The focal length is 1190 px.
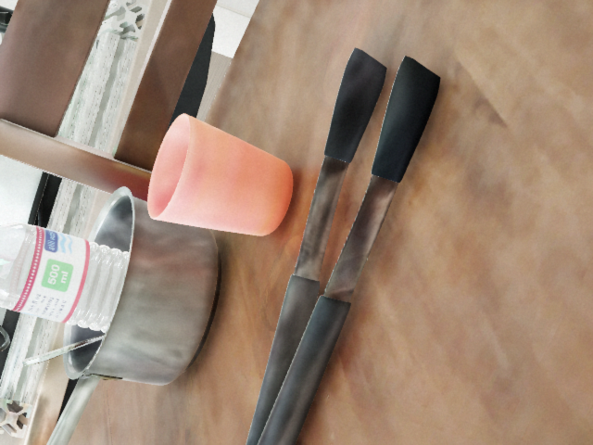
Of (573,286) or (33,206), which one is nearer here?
(573,286)

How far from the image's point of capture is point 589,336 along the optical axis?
49.6 centimetres

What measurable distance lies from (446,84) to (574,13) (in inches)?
4.50

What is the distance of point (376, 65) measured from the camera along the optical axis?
2.445 ft

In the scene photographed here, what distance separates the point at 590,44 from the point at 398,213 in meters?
0.169

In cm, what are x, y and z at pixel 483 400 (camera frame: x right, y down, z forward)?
(8.7, 8.2, 55.5)

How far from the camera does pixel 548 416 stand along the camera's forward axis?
50.7 cm

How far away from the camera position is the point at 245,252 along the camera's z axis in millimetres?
894

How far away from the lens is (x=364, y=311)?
0.689 m

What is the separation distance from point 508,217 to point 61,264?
1.298ft

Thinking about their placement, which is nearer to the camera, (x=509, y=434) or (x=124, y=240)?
(x=509, y=434)

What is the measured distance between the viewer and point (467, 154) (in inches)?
24.86

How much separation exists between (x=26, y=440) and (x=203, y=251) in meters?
0.511

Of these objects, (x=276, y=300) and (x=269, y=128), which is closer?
(x=276, y=300)

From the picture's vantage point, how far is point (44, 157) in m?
1.124

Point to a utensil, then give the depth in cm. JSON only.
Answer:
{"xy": [61, 350], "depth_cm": 95.9}

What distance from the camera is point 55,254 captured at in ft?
2.835

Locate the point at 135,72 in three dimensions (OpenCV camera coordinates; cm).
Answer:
(-18.2, -16.9, 135.3)

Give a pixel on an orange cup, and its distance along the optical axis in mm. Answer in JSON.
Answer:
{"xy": [213, 169], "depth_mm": 800}
